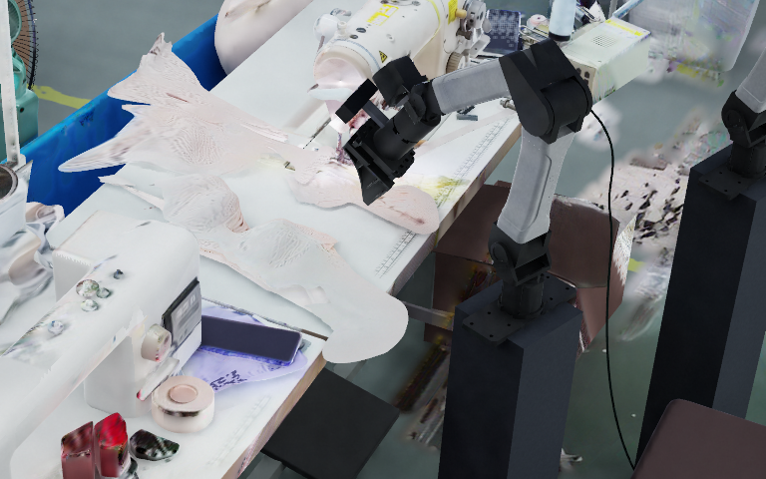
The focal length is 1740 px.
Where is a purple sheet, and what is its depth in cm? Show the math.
Location: (243, 369)
Opposite edges: (182, 372), (308, 361)
Size in the image = sqrt((308 - 182)^2 + (372 - 361)^2) = 126 px
True size ≈ 18.2 cm
Depth = focal length * true size / size in the image = 1740 * 18.2 / 126 = 251.3 cm
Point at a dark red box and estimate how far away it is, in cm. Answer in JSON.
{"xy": [77, 452], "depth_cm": 226.8}
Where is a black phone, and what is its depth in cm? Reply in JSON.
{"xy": [280, 340], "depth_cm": 256.4}
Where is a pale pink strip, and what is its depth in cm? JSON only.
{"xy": [424, 150], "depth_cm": 302.7}
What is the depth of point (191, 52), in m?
3.377
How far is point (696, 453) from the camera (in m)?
2.905
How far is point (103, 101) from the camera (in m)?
3.150
